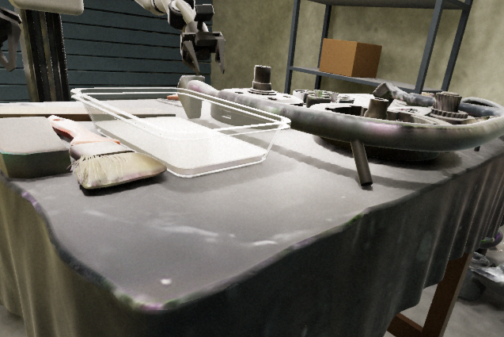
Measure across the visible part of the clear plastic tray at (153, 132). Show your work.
Actual size: about 15.2 cm
Edges: (83, 104), (266, 156)
Size in pixels = sqrt((266 - 83)^2 + (156 - 104)^2) = 190 px
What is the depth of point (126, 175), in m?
0.231
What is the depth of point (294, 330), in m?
0.216
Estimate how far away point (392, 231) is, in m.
0.277
